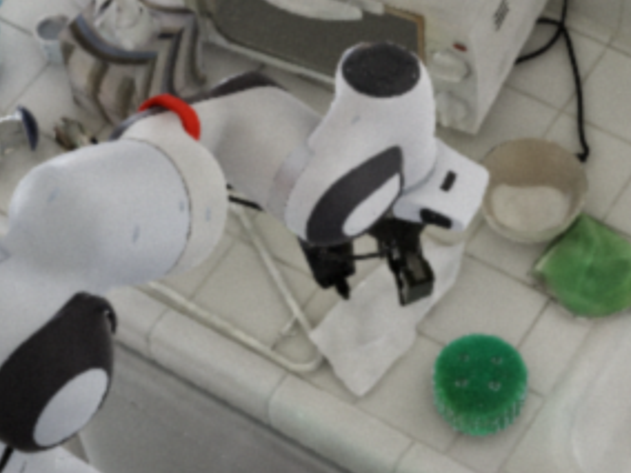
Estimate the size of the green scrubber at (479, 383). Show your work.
Actual span ≈ 10.7 cm
Edges: (479, 333), (479, 435)
Span in pixels = 435 - 333 = 102 px
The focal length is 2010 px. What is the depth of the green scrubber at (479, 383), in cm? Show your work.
Distance = focal length × actual span / span in pixels = 2010 × 10.7 / 102 = 210.9 cm
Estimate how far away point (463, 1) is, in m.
2.168
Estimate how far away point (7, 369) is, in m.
1.373
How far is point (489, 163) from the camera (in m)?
2.231
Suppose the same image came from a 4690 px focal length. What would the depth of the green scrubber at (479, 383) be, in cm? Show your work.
Distance = focal length × actual span / span in pixels = 4690 × 10.7 / 102 = 492.0 cm
